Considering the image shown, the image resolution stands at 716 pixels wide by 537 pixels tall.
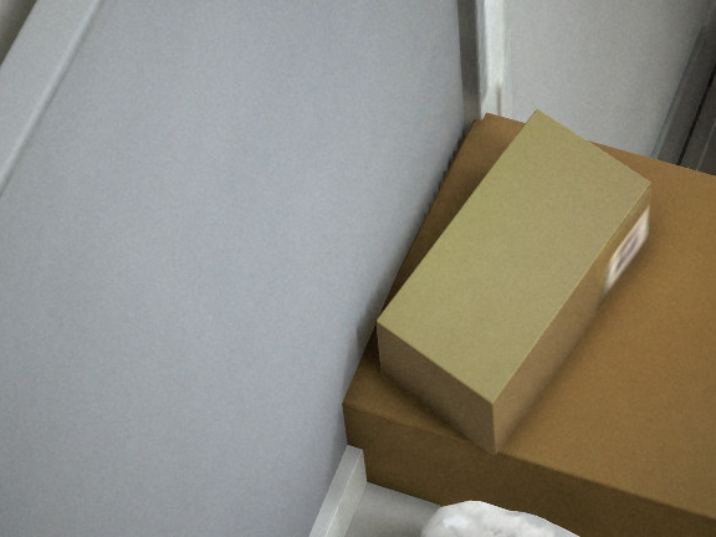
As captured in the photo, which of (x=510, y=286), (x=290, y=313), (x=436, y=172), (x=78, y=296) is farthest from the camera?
(x=436, y=172)

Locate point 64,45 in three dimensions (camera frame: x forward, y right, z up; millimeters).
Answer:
(904, -96, 72)

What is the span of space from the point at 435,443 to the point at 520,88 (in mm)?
440

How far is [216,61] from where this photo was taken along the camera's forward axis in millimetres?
1050

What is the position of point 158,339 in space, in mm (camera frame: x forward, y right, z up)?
(1071, -77, -28)

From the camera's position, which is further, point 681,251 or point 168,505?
point 681,251

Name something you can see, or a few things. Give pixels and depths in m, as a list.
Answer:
- small carton (552,194): 1.379 m

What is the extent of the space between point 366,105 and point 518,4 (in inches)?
17.22

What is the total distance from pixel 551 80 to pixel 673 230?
17.23 inches

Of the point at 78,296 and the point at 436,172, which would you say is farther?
the point at 436,172

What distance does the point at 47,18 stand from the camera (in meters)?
0.911

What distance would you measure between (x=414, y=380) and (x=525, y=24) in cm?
42.3

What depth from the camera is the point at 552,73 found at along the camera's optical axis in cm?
184.6

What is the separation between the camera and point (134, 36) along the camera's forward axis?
95.7 centimetres

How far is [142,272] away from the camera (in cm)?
103.1

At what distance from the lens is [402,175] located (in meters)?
1.377

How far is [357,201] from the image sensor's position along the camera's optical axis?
4.287 ft

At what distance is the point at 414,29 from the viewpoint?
1.325 metres
